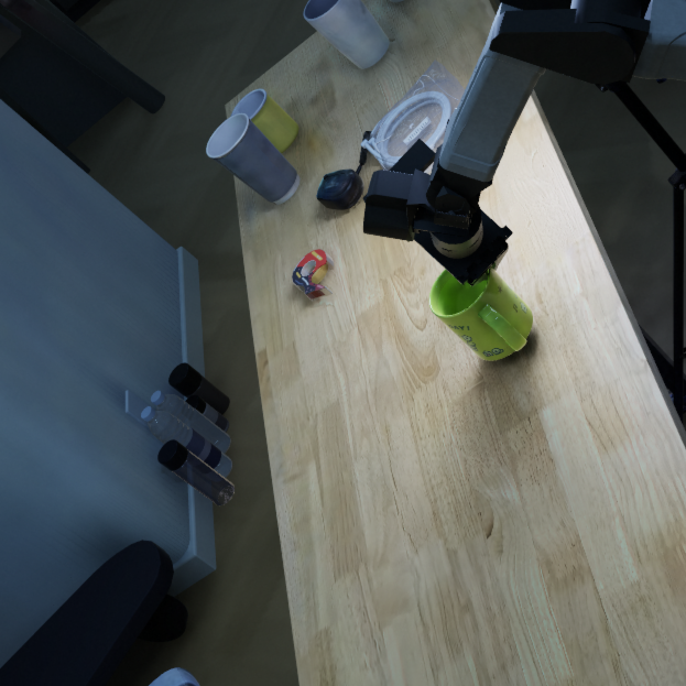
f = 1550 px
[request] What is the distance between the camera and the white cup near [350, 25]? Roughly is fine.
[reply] 239cm
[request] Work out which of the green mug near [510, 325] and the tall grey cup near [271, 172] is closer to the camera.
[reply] The green mug
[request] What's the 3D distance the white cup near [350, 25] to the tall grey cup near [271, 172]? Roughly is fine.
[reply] 27cm
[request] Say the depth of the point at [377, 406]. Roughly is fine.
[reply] 193cm
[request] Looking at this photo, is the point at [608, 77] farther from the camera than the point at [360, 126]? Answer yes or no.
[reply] No
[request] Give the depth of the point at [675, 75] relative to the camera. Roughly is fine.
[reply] 136cm
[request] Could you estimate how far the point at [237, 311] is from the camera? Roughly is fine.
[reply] 371cm
